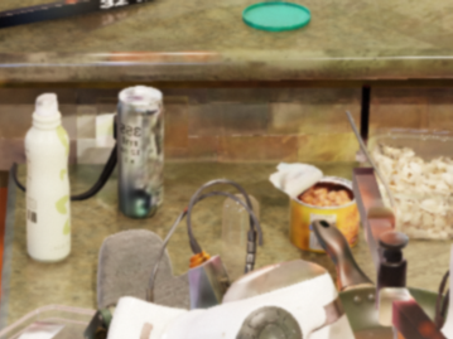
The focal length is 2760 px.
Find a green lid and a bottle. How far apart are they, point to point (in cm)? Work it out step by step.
Green lid: at (275, 11), depth ≈ 347.0 cm
Bottle: at (49, 137), depth ≈ 317.3 cm
Gap in the image plane ≈ 33.5 cm
Depth gap = 347.0 − 317.3 = 29.7 cm
Distance = √(gap in the image plane² + depth gap²) = √(33.5² + 29.7²) = 44.8 cm
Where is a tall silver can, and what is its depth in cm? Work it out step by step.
Position in the image: (140, 192)
Edges: (140, 87), (140, 219)
Size in the image = 219 − 87 = 132 px
Real size ≈ 16.0 cm
Distance = focal length × real size / size in the image = 2760 × 16.0 / 132 = 334.5 cm
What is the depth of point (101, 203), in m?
3.386
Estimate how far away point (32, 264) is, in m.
3.248
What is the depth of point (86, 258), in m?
3.257
